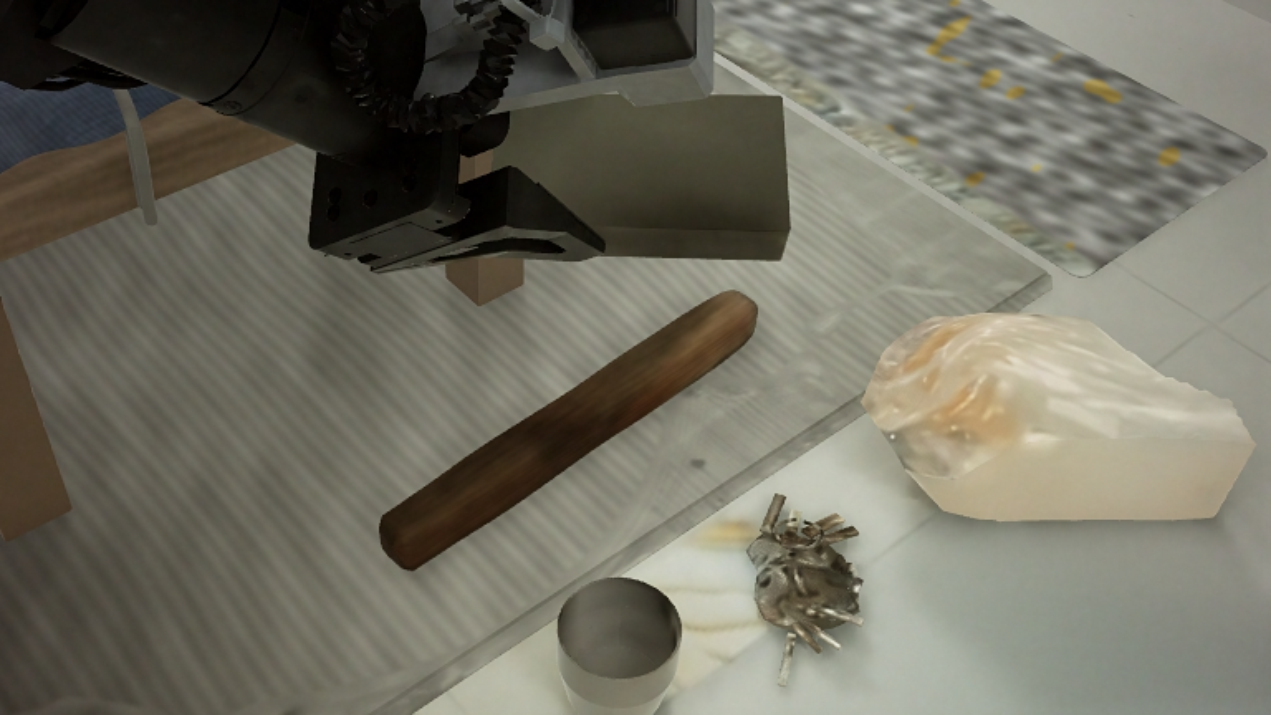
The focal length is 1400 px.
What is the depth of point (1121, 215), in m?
1.083
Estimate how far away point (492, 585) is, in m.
0.791
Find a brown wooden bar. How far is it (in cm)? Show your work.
Location: (646, 386)
Opposite edges: (552, 401), (587, 453)
Size in pixels = sqrt((587 - 552)^2 + (453 - 401)^2) = 63 px
Physical size ≈ 3.8 cm
Depth = focal length * physical size / size in pixels = 1400 * 3.8 / 63 = 84.4 cm
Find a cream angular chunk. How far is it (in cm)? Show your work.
Location: (945, 401)
Opposite edges: (870, 417), (1240, 417)
Size in pixels = 1240 - 870 = 370 px
Physical size ≈ 21.6 cm
Depth = focal length * physical size / size in pixels = 1400 * 21.6 / 370 = 81.7 cm
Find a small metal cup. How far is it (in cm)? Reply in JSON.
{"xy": [611, 629], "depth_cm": 76.2}
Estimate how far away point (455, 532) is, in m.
0.797
